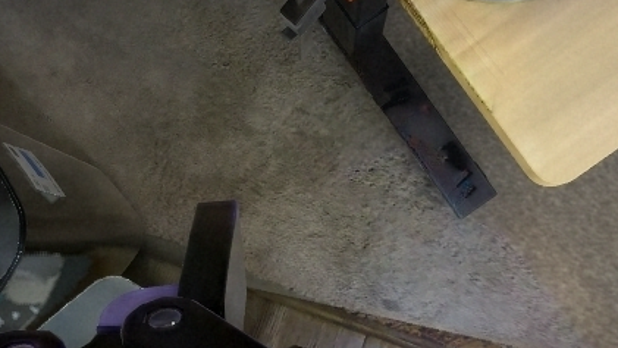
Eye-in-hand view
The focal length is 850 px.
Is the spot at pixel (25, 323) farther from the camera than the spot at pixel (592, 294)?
No.

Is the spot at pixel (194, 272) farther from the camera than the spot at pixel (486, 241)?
No.

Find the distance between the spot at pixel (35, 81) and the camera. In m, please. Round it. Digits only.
1.4

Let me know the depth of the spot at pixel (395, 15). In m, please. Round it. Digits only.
1.4

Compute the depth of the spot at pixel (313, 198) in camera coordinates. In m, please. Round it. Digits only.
1.4

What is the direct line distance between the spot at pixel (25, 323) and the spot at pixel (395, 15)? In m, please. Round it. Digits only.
0.8

